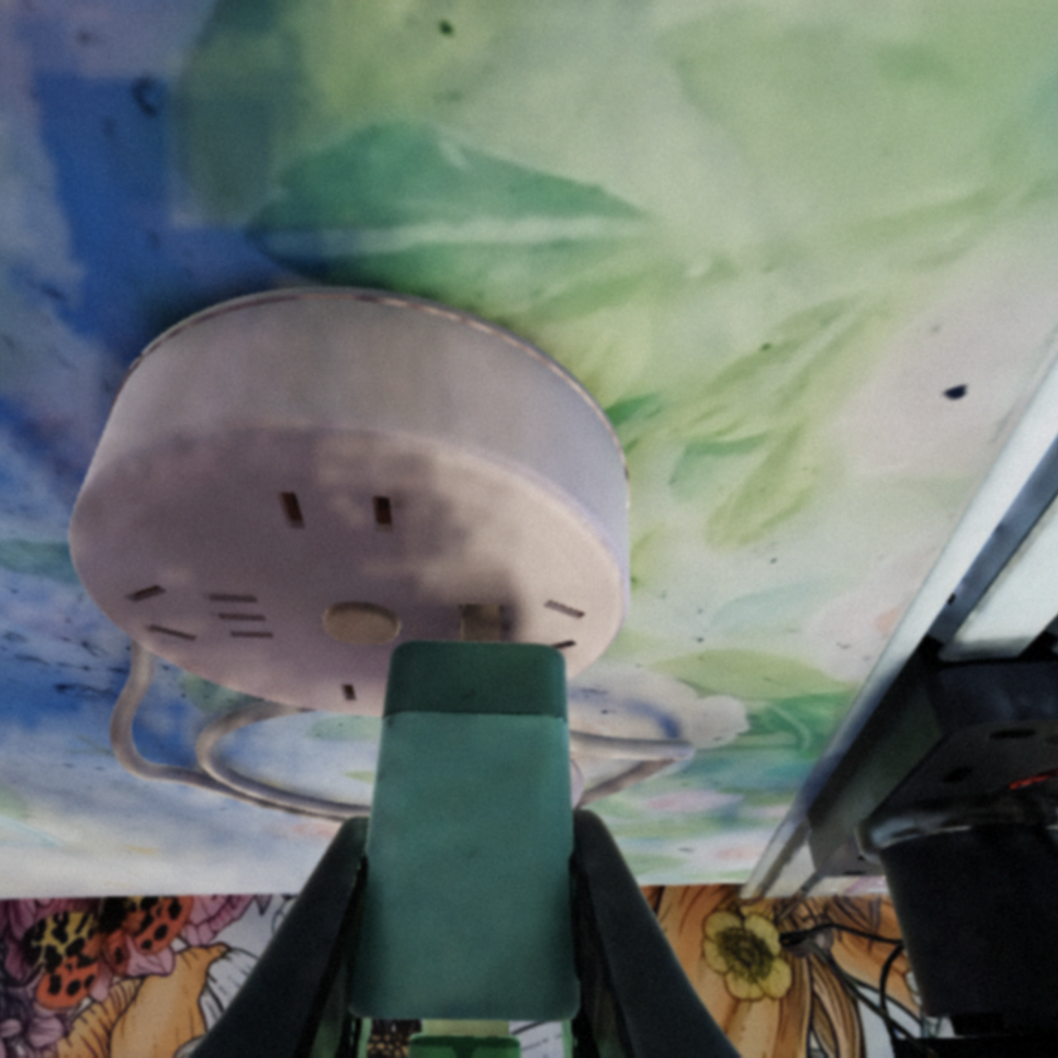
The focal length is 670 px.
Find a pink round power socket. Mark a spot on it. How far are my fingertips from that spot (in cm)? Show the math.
Where the fingertips would meet: pixel (471, 844), depth ~ 9.7 cm
Pink round power socket: pixel (285, 544), depth ~ 10.1 cm
Forward = object depth - fingertip depth = 10.1 - 9.7 = 0.4 cm
Right of the fingertips ~ -2.8 cm
Down from the fingertips ~ -4.3 cm
Total distance = sqrt(forward**2 + right**2 + down**2) = sqrt(0.4**2 + (-2.8)**2 + (-4.3)**2) = 5.1 cm
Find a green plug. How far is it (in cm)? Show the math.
Position in the image: (482, 840)
Edge pixels: (367, 831), (573, 831)
Size in the image = 573 - 367 = 206 px
Real size ~ 2.5 cm
Depth = focal length * real size / size in the image = 670 * 2.5 / 206 = 8.1 cm
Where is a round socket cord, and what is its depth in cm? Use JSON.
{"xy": [122, 715], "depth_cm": 19.4}
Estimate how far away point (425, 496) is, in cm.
9.2
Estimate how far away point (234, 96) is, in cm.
7.9
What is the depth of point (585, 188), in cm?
8.7
